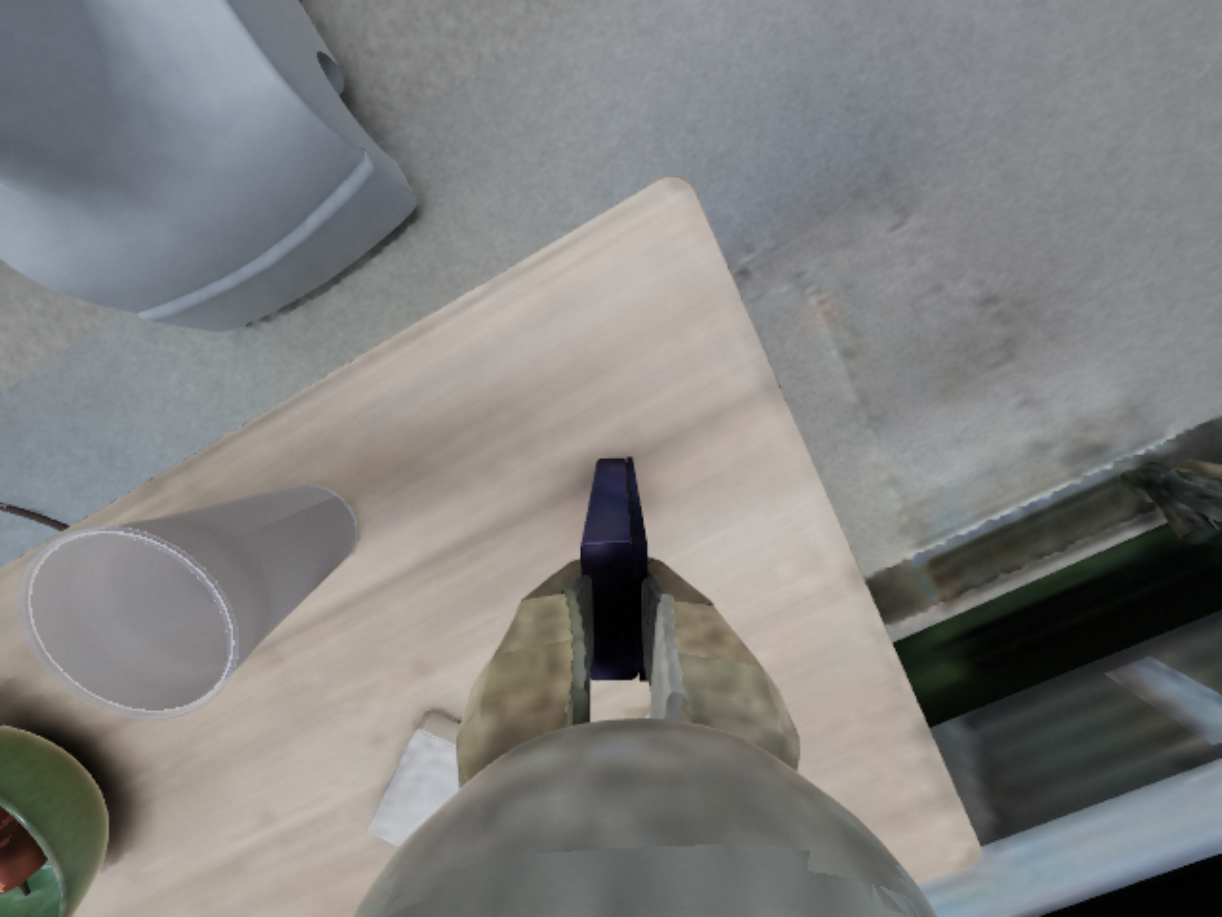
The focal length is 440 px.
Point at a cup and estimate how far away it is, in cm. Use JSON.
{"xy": [155, 646], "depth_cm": 23.2}
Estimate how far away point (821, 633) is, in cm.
33.1
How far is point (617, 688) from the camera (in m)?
0.343
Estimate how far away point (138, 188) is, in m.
0.414
